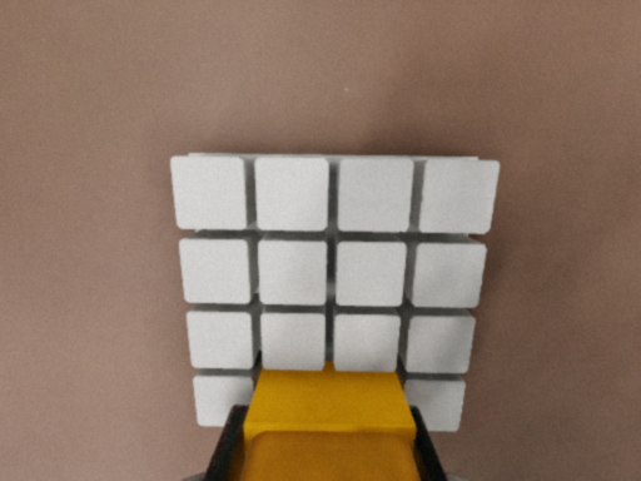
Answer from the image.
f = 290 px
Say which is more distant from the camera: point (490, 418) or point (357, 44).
point (490, 418)

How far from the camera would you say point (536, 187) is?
about 13 cm

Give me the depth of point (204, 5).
about 12 cm

